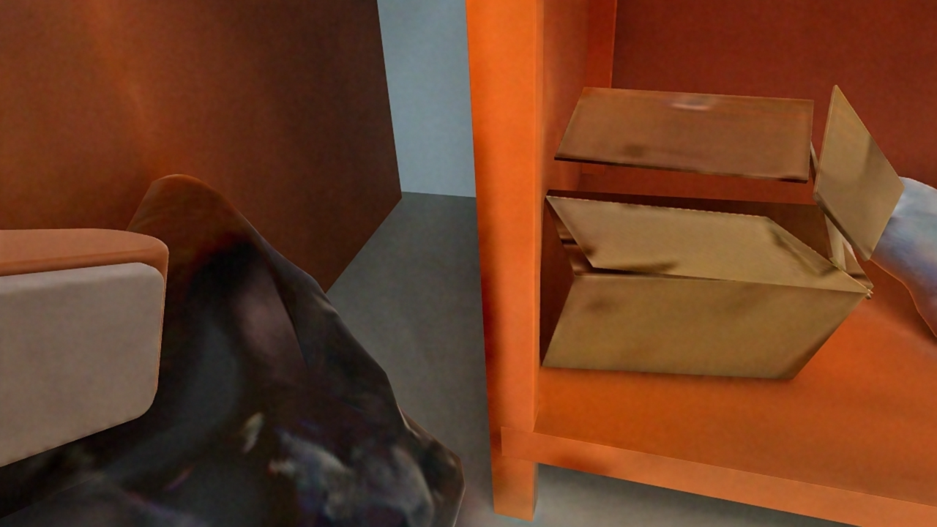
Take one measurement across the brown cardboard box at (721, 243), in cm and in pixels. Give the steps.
Actual span ≈ 28.6 cm
Endpoints: (715, 375), (729, 95)
Apparent span = √((729 − 715)² + (375 − 95)²) = 280 px
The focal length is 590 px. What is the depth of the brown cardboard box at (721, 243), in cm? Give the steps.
Distance from the camera = focal length × actual span ÷ apparent span = 590 × 28.6 ÷ 280 = 60.3 cm
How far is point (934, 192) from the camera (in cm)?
63.7
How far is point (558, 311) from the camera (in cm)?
60.4
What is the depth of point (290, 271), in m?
0.561
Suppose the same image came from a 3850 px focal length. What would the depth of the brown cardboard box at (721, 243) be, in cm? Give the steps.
Distance from the camera = focal length × actual span ÷ apparent span = 3850 × 28.6 ÷ 280 = 393.2 cm
